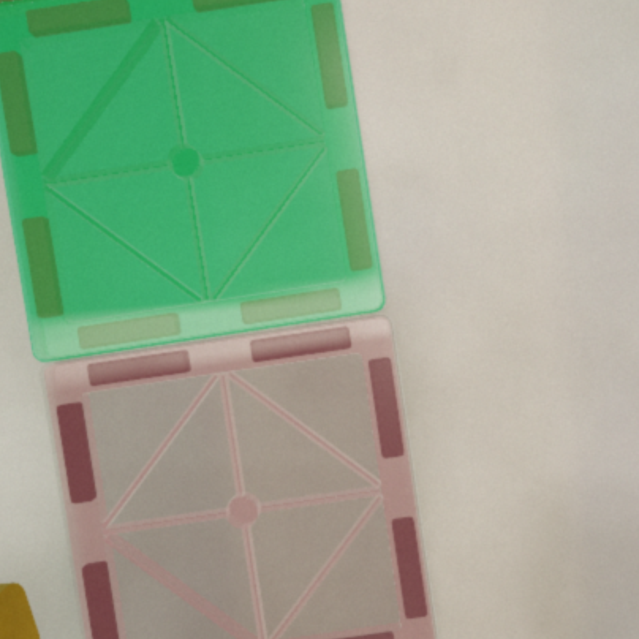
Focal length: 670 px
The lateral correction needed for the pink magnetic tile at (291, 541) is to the left.
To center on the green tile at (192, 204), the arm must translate left.
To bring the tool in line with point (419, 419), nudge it right.
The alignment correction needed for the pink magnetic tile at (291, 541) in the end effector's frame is 13 mm to the left and 28 mm down.
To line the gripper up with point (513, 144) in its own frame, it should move 36 mm to the right and 47 mm up.
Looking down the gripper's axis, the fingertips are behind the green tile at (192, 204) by 69 mm.
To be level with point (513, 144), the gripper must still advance 79 mm.
